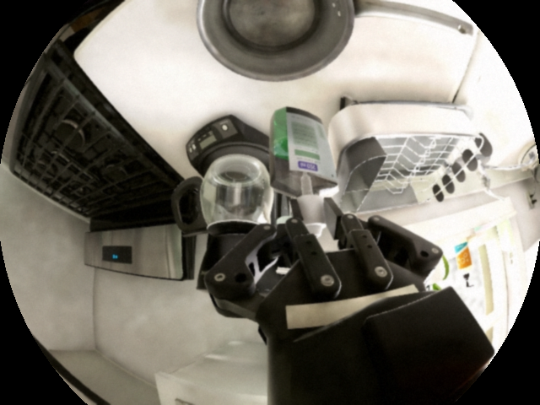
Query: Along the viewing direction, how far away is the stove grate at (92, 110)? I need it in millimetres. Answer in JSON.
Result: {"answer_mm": 207}
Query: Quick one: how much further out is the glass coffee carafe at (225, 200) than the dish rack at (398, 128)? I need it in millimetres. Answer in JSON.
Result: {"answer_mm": 94}
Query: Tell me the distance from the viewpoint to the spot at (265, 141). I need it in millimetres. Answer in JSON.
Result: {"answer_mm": 354}
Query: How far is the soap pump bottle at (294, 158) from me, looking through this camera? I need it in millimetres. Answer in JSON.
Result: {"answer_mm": 165}
